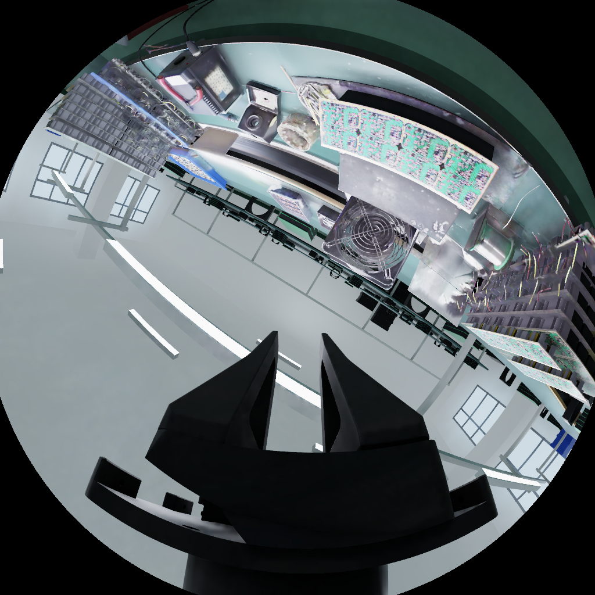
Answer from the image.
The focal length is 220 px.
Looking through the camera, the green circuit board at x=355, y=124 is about 26 centimeters away.
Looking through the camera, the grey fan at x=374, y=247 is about 44 centimeters away.
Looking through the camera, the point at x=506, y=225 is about 26 centimeters away.
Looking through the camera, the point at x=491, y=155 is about 17 centimeters away.
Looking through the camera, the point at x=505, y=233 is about 31 centimeters away.
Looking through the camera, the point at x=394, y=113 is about 21 centimeters away.
